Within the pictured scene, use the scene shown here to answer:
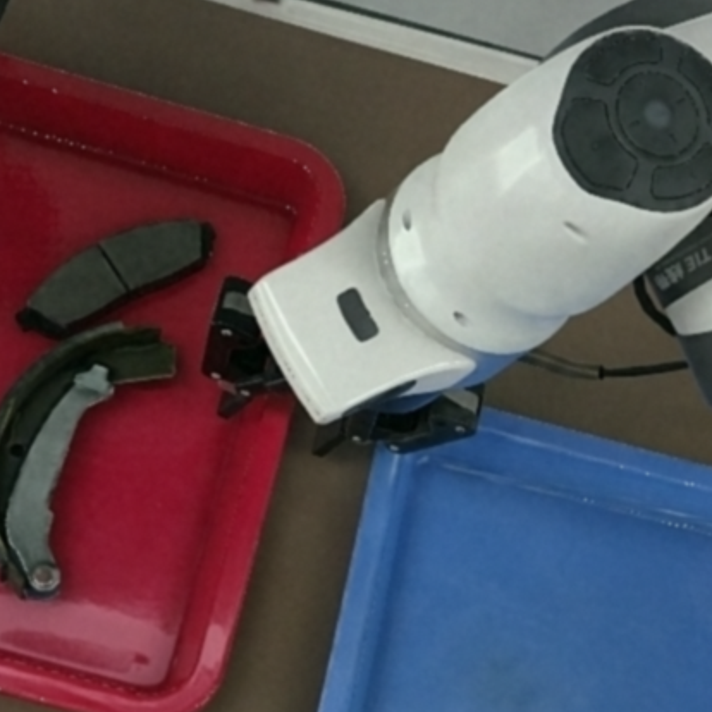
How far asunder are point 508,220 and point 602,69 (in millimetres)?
64

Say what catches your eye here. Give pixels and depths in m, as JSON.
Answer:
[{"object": "blue tray", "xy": [601, 690], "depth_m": 0.957}]

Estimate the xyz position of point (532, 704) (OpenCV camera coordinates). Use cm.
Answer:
(8.9, 17.5, 94.8)

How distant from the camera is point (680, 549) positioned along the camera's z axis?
99.7 centimetres

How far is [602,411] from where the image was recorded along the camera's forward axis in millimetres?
1029

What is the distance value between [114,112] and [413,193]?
313 mm

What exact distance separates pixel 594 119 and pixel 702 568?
39.7cm

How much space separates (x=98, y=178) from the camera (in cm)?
103.5

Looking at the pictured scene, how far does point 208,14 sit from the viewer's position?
1.095 meters

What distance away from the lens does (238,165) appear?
1.034 meters

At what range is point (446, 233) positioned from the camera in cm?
72.1

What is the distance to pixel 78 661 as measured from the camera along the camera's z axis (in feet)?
3.018

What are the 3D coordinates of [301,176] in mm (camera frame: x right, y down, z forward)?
(-29, -96, 1029)

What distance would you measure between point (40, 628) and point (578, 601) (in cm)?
27.3

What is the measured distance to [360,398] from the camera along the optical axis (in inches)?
29.80
